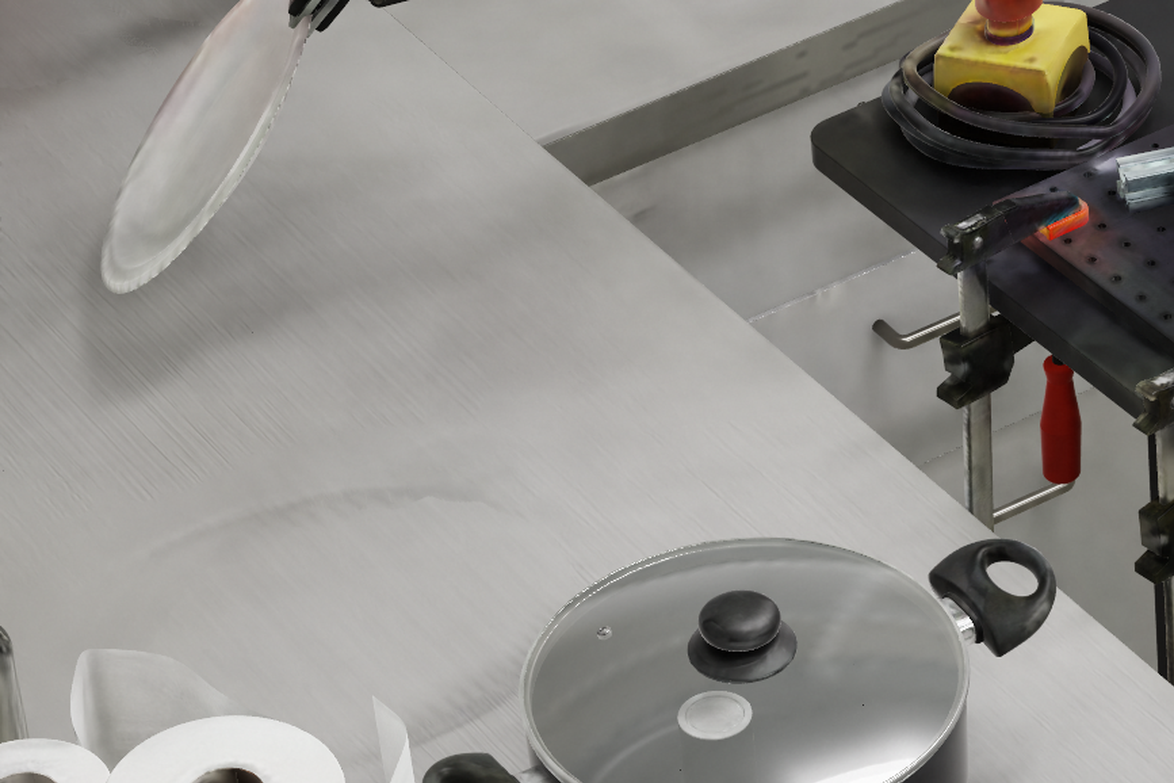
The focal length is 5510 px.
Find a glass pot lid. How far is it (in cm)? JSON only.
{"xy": [848, 705], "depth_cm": 295.7}
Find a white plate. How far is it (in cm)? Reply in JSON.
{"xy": [240, 111], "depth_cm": 346.8}
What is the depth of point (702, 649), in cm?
298.4
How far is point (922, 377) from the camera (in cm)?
397.6
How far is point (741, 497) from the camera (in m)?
3.31
